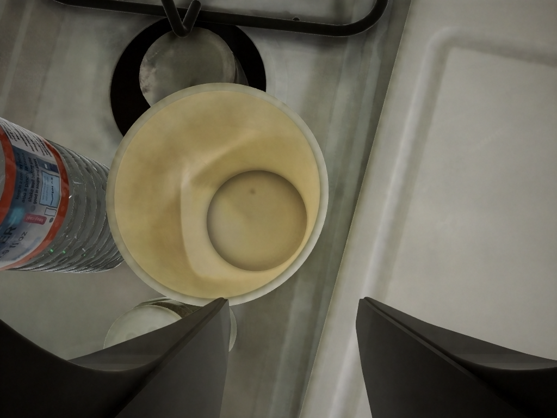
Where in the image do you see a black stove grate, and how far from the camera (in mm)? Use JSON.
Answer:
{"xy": [131, 7], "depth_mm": 312}

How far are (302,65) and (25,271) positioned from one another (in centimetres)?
21.9

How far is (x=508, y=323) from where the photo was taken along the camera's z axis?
21.4cm

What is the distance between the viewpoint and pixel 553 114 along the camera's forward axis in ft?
0.732

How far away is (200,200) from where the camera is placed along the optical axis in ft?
0.928

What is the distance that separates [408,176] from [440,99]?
0.129 ft

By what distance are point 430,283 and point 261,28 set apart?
7.59 inches

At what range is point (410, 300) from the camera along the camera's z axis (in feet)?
0.721

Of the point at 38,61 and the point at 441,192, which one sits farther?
the point at 38,61

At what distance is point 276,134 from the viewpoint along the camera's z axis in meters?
0.225

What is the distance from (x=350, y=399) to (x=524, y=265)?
9.7cm

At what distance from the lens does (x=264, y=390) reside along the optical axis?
285 mm

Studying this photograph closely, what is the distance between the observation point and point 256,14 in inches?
12.47

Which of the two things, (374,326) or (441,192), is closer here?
(374,326)

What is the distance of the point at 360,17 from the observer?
11.80 inches

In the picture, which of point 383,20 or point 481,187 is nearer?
point 481,187

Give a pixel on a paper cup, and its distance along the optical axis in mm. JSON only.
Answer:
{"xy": [191, 227], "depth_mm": 271}

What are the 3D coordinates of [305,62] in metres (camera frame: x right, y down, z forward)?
(0.017, -0.092, 0.309)

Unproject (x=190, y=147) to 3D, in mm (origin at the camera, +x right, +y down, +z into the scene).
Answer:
(-43, -30, 238)
